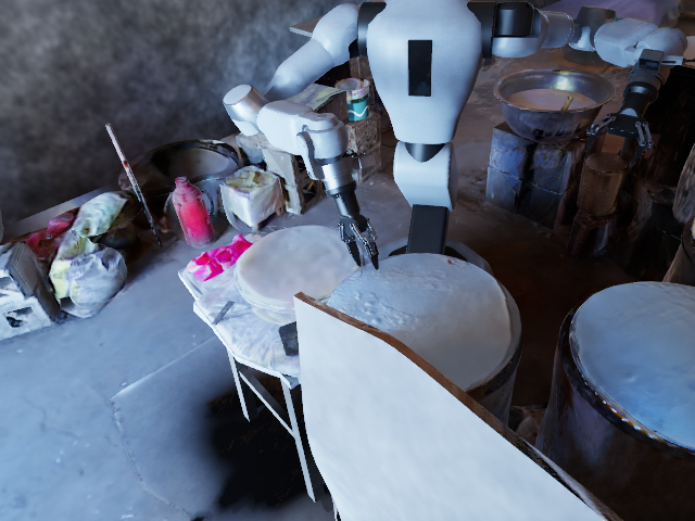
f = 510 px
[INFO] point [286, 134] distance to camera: 1.13m
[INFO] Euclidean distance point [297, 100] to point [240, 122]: 1.37m
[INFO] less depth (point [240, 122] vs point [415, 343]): point [415, 343]
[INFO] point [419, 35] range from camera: 1.23m
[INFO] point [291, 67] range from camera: 1.31m
